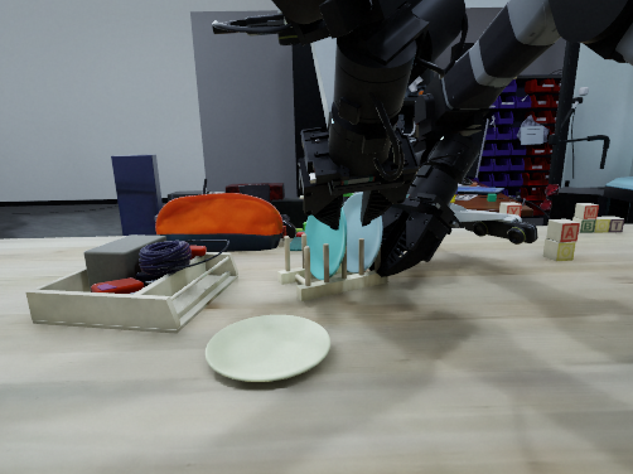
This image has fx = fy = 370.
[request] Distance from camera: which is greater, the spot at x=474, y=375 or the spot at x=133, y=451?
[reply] the spot at x=474, y=375
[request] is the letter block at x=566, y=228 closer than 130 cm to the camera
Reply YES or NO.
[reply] YES
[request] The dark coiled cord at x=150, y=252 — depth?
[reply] 44.4 cm
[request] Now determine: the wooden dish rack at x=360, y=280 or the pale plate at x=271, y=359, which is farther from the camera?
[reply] the wooden dish rack
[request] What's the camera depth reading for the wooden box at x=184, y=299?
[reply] 45.7 cm
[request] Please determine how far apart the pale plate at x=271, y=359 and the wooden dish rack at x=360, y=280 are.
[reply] 19.3 cm
